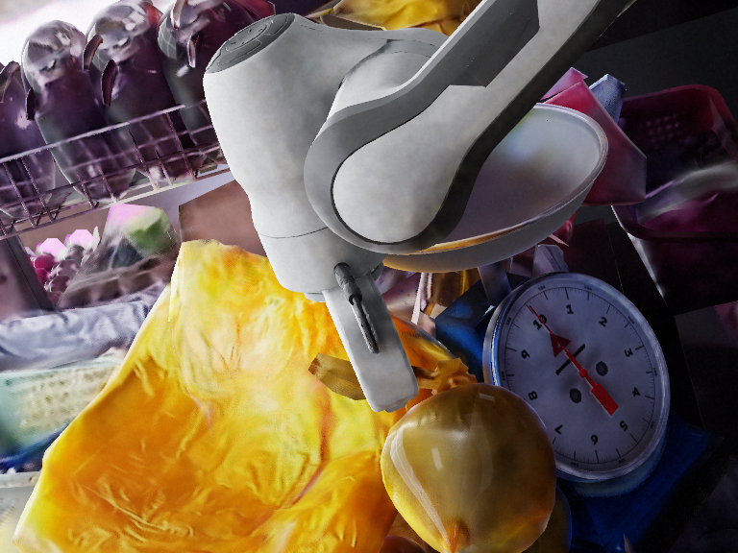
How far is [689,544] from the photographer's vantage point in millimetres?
2074

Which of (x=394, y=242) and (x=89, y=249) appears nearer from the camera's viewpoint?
(x=394, y=242)

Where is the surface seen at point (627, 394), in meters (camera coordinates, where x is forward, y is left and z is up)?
(1.341, -0.242, -0.110)

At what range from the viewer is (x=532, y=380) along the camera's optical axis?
1.29m

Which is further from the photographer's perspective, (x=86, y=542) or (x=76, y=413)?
(x=76, y=413)

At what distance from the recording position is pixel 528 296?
132.4 centimetres

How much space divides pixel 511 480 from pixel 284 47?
13.75 inches

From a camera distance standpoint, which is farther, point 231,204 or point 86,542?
point 231,204

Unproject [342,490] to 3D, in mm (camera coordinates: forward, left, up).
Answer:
(1235, 23, -184)

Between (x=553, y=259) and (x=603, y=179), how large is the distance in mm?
213

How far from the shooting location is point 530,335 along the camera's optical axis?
1.31 m

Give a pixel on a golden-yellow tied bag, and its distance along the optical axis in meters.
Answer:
(438, 474), 1.027 meters

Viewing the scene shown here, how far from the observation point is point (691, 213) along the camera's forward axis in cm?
187.9

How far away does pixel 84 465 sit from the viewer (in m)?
1.34

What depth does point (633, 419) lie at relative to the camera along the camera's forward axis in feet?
4.38

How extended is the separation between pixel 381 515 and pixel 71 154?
62.4 cm

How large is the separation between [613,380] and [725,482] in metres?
0.79

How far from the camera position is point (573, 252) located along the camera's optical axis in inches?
70.87
